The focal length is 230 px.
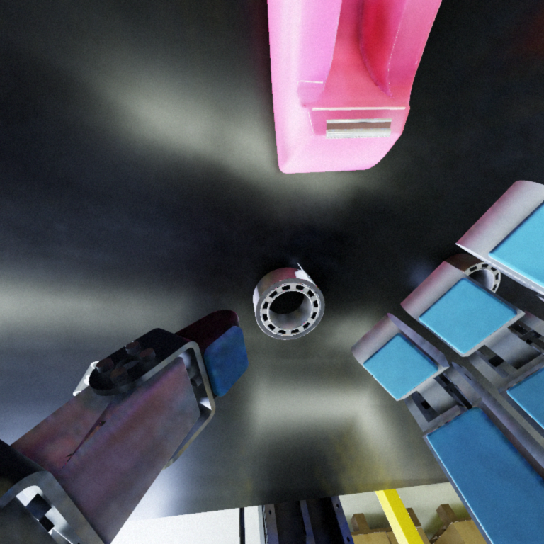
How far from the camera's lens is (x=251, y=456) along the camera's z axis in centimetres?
20.3

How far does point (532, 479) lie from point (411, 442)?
22.0cm

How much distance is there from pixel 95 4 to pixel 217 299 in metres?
0.133

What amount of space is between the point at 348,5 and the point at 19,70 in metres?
0.132

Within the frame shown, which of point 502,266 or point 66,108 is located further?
point 66,108

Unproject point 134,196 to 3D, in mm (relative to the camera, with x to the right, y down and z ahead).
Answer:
(-67, -37, 112)

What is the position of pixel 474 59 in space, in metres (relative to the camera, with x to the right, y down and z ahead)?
(0.099, -0.104, 0.112)

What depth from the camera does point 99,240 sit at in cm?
11.7

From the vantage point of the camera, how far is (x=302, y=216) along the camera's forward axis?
0.128 m

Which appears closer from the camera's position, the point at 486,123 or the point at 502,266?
the point at 502,266

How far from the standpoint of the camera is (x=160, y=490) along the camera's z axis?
0.658ft

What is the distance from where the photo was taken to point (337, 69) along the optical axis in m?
0.091

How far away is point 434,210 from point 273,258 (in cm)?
10.3

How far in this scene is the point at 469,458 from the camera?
0.244 feet

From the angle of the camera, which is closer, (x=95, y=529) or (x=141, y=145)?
(x=95, y=529)

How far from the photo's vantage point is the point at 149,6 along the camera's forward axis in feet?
0.289

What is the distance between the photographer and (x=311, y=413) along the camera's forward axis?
7.60 inches
